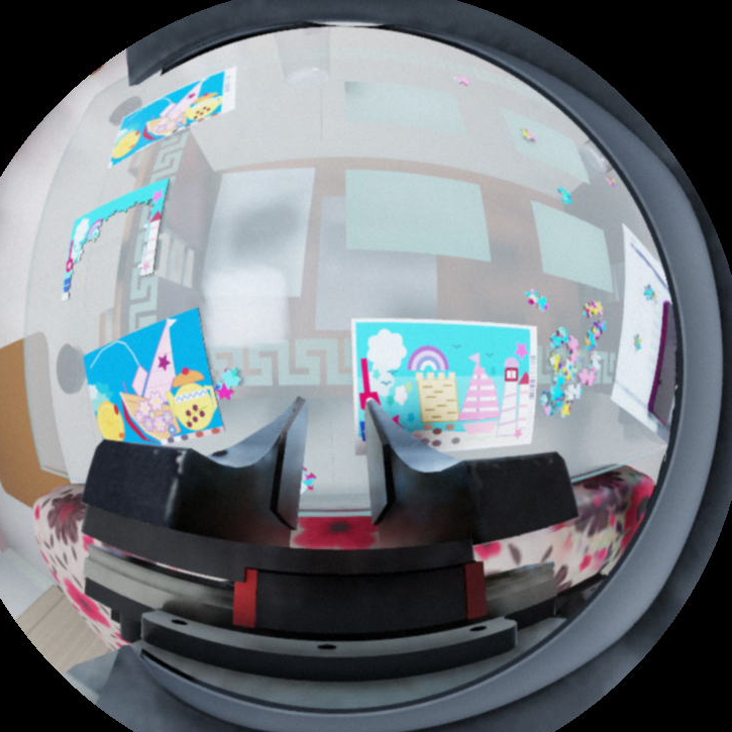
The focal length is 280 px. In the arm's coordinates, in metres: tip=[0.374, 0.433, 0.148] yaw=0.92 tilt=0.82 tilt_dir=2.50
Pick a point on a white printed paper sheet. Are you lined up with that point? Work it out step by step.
White printed paper sheet: at (635, 319)
Spot straight below the gripper: (336, 384)
Gap right in the image: about 0.355 m
Gap up in the image: about 0.088 m
Image right, in the arm's axes = (cos(yaw), sin(yaw)) = (cos(0.92), sin(0.92)) = (0.606, 0.796)
Image up, in the arm's axes = (-sin(yaw), cos(yaw)) = (-0.796, 0.606)
Move = gap right * image right + gap up * image up = 0.355 * (0.606, 0.796) + 0.088 * (-0.796, 0.606) = (0.145, 0.336) m
New position = tip + move = (0.374, 0.433) + (0.145, 0.336) = (0.519, 0.769) m
Length of the move = sqrt(0.145^2 + 0.336^2) = 0.366 m
Lined up (within 0.02 m)? 0.366 >= 0.02, so no
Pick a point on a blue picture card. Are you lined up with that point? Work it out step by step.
Blue picture card: at (220, 102)
Spot straight below the gripper: (336, 384)
Gap right in the image: about -0.134 m
Gap up in the image: about 0.303 m
Image right, in the arm's axes = (cos(yaw), sin(yaw)) = (cos(0.92), sin(0.92)) = (0.606, 0.796)
Image up, in the arm's axes = (-sin(yaw), cos(yaw)) = (-0.796, 0.606)
Move = gap right * image right + gap up * image up = -0.134 * (0.606, 0.796) + 0.303 * (-0.796, 0.606) = (-0.322, 0.077) m
New position = tip + move = (0.374, 0.433) + (-0.322, 0.077) = (0.052, 0.510) m
Length of the move = sqrt((-0.322)^2 + 0.077^2) = 0.331 m
Lined up (within 0.02 m)? 0.331 >= 0.02, so no
